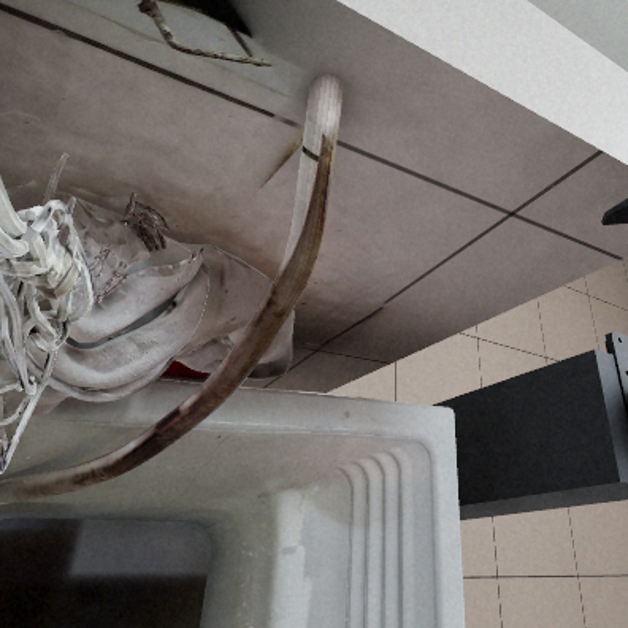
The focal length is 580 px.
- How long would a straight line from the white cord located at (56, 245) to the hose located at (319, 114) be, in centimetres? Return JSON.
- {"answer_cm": 15.0}
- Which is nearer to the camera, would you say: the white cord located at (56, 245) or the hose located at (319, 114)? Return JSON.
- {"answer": "white cord"}
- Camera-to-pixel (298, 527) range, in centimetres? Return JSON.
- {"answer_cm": 60.5}
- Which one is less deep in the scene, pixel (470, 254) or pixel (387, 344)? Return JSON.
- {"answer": "pixel (470, 254)"}
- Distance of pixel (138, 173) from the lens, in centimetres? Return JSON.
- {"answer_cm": 39.0}
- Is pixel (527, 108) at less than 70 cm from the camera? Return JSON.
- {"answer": true}
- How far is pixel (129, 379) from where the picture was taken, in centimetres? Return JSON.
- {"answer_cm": 38.7}
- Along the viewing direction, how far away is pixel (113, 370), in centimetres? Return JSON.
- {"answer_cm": 37.6}
